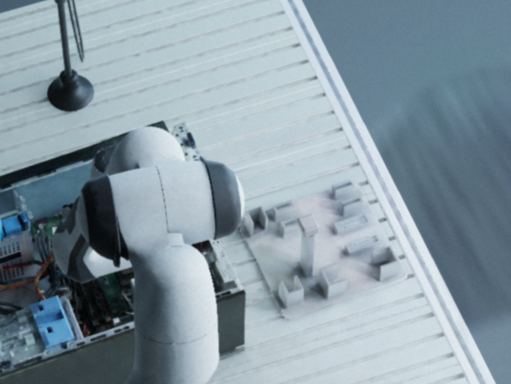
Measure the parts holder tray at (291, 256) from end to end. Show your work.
Actual span ≈ 22.0 cm
Endpoints: (259, 268), (380, 225)
Span in pixels = √((380 − 259)² + (268 − 225)²) = 128 px
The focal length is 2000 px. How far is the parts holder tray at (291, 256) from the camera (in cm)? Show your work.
Depth = focal length × actual span ÷ span in pixels = 2000 × 22.0 ÷ 128 = 343.8 cm
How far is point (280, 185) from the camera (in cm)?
341.8
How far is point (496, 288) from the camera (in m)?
4.221
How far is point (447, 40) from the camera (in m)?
4.604
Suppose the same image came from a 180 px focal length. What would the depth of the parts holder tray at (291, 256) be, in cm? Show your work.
Depth = focal length × actual span ÷ span in pixels = 180 × 22.0 ÷ 128 = 30.9 cm
